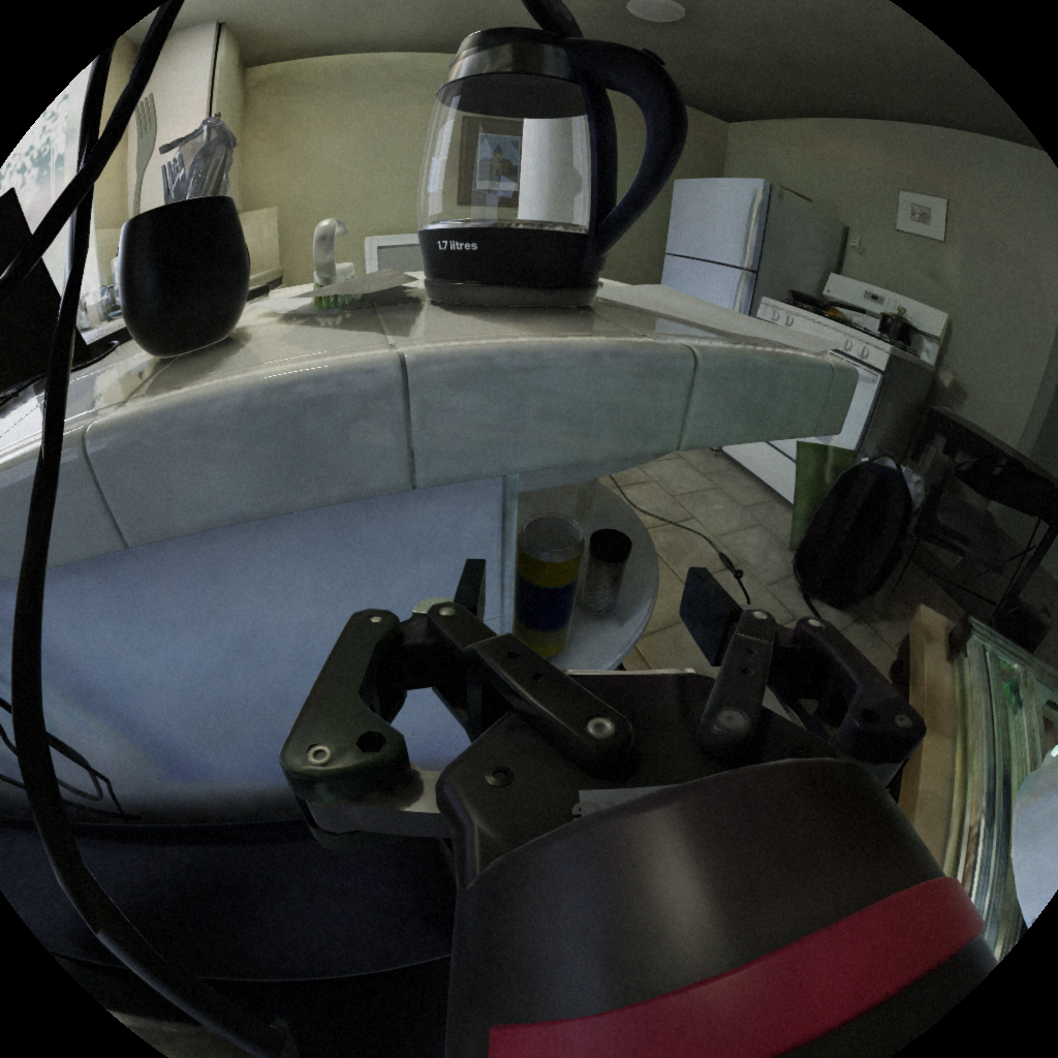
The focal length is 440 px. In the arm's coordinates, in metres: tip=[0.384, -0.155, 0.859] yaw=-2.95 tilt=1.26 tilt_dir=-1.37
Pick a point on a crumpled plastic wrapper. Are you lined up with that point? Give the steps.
Crumpled plastic wrapper: at (203, 150)
Going straight down, the gripper lands at: (517, 880)
Error right in the picture ≈ -0.265 m
Error up in the picture ≈ 0.168 m
Picture right, in the arm's axes = (cos(yaw), sin(yaw)) = (cos(-2.95), sin(-2.95)) = (-0.982, -0.190)
Picture up, in the arm's axes = (-sin(yaw), cos(yaw)) = (0.190, -0.982)
Move = error right × picture right + error up × picture up = -0.265 × (-0.982, -0.190) + 0.168 × (0.190, -0.982) = (0.292, -0.115) m
Goal = tip + move = (0.384, -0.155) + (0.292, -0.115) = (0.676, -0.270) m
Length of the move = √(0.292² + (-0.115)²) = 0.314 m
Lined up (within 0.02 m)? 0.314 ≥ 0.02, so no
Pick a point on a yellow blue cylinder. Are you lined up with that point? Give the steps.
Yellow blue cylinder: at (541, 583)
Going straight down, the gripper lands at: (517, 880)
Error right in the picture ≈ -0.004 m
Error up in the picture ≈ 0.140 m
Picture right, in the arm's axes = (cos(yaw), sin(yaw)) = (cos(-2.95), sin(-2.95)) = (-0.982, -0.190)
Picture up, in the arm's axes = (-sin(yaw), cos(yaw)) = (0.190, -0.982)
Move = error right × picture right + error up × picture up = -0.004 × (-0.982, -0.190) + 0.140 × (0.190, -0.982) = (0.031, -0.137) m
Goal = tip + move = (0.384, -0.155) + (0.031, -0.137) = (0.415, -0.292) m
Length of the move = √(0.031² + (-0.137)²) = 0.140 m
Lined up (within 0.02 m)? 0.140 ≥ 0.02, so no
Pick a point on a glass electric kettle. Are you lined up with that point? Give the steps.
Glass electric kettle: at (515, 144)
Going straight down, the gripper lands at: (517, 880)
Error right in the picture ≈ -0.041 m
Error up in the picture ≈ 0.198 m
Picture right, in the arm's axes = (cos(yaw), sin(yaw)) = (cos(-2.95), sin(-2.95)) = (-0.982, -0.190)
Picture up, in the arm's axes = (-sin(yaw), cos(yaw)) = (0.190, -0.982)
Move = error right × picture right + error up × picture up = -0.041 × (-0.982, -0.190) + 0.198 × (0.190, -0.982) = (0.078, -0.187) m
Goal = tip + move = (0.384, -0.155) + (0.078, -0.187) = (0.462, -0.342) m
Length of the move = √(0.078² + (-0.187)²) = 0.203 m
Lined up (within 0.02 m)? 0.203 ≥ 0.02, so no
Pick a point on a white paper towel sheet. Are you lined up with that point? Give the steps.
White paper towel sheet: at (291, 307)
Going straight down, the gripper lands at: (517, 880)
Error right in the picture ≈ -0.239 m
Error up in the picture ≈ 0.249 m
Picture right, in the arm's axes = (cos(yaw), sin(yaw)) = (cos(-2.95), sin(-2.95)) = (-0.982, -0.190)
Picture up, in the arm's axes = (-sin(yaw), cos(yaw)) = (0.190, -0.982)
Move = error right × picture right + error up × picture up = -0.239 × (-0.982, -0.190) + 0.249 × (0.190, -0.982) = (0.282, -0.199) m
Goal = tip + move = (0.384, -0.155) + (0.282, -0.199) = (0.666, -0.354) m
Length of the move = √(0.282² + (-0.199)²) = 0.345 m
Lined up (within 0.02 m)? 0.345 ≥ 0.02, so no
